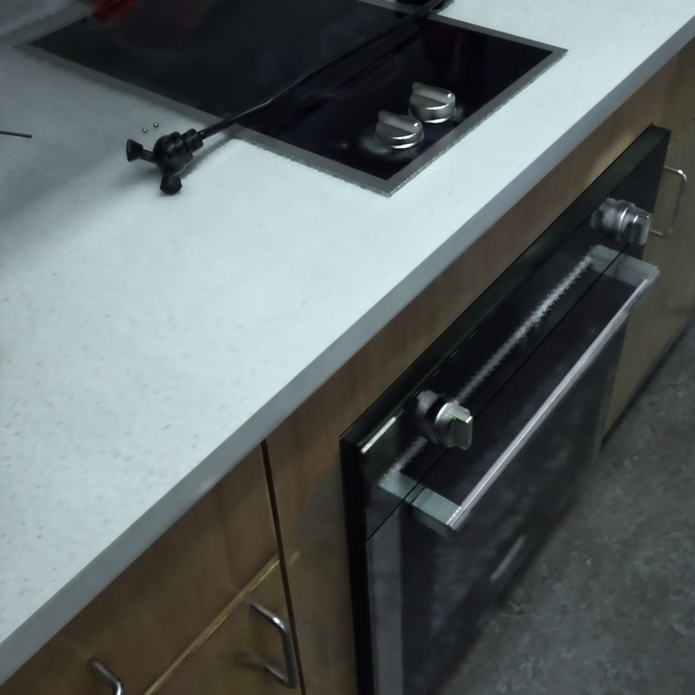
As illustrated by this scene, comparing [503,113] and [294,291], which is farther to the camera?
[503,113]

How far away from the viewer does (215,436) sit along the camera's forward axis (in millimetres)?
577

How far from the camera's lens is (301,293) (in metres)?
0.674

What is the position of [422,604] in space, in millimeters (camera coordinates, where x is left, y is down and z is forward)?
(-84, 289, 1035)

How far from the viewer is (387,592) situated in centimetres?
92.5

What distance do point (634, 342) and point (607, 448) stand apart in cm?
27.4

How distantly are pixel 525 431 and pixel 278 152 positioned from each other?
1.232 ft

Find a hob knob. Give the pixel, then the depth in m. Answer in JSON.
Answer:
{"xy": [433, 110], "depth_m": 0.822}

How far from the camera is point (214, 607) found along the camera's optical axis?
2.281ft

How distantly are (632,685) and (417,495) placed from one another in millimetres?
676

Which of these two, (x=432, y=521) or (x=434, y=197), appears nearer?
(x=434, y=197)

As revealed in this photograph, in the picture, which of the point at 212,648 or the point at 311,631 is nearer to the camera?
the point at 212,648

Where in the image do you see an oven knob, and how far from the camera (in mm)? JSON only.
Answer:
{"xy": [453, 424], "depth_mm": 816}

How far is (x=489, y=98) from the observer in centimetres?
86.2

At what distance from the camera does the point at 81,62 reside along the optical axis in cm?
95.1

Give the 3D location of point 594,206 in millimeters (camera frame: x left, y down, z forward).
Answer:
(-260, -148, 967)

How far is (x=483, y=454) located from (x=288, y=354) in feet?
1.403

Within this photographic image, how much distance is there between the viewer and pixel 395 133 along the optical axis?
0.800m

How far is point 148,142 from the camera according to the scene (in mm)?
839
